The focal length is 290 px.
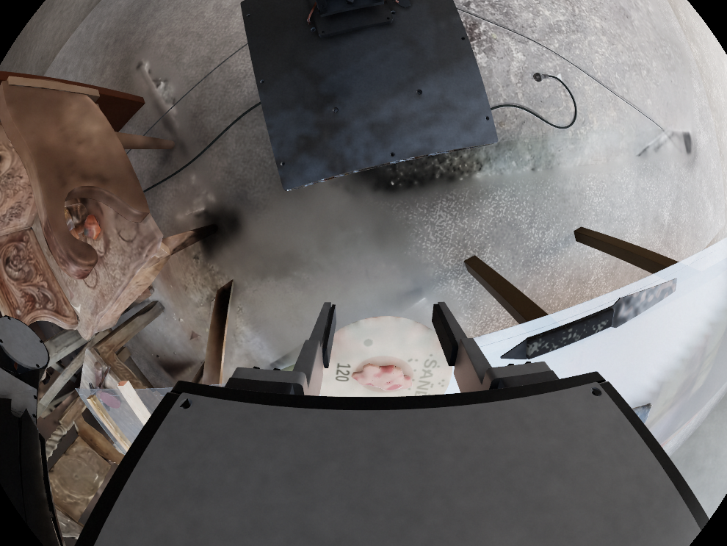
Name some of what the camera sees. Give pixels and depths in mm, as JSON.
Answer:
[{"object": "yellow wooden strip", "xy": [110, 423], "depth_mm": 223}, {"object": "brown plank", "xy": [218, 323], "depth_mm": 935}, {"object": "dark pointed knife", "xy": [529, 349], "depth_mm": 175}, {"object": "long pale wooden strip", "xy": [140, 410], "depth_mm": 205}, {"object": "carved wooden furniture", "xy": [50, 275], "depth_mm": 592}]

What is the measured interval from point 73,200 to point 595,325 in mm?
1125

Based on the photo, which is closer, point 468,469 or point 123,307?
point 468,469

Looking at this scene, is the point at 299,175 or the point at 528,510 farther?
the point at 299,175

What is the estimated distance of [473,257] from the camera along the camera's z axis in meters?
1.023

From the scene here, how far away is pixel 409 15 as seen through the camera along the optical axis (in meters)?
0.477

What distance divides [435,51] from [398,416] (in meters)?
0.705

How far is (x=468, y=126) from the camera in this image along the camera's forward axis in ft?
1.841

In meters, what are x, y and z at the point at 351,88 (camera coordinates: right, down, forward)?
(-0.027, -0.398, 0.541)

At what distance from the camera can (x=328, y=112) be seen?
1.833 feet

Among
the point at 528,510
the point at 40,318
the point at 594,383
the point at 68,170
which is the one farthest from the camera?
the point at 40,318

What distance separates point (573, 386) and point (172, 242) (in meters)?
0.899

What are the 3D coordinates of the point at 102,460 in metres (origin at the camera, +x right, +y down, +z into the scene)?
(-1.090, 0.776, 0.673)

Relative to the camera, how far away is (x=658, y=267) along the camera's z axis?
55.2cm

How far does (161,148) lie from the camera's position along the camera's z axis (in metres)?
0.829

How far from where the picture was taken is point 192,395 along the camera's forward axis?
75 millimetres

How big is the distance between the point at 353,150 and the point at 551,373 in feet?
1.930

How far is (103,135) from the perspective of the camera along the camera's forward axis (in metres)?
0.458
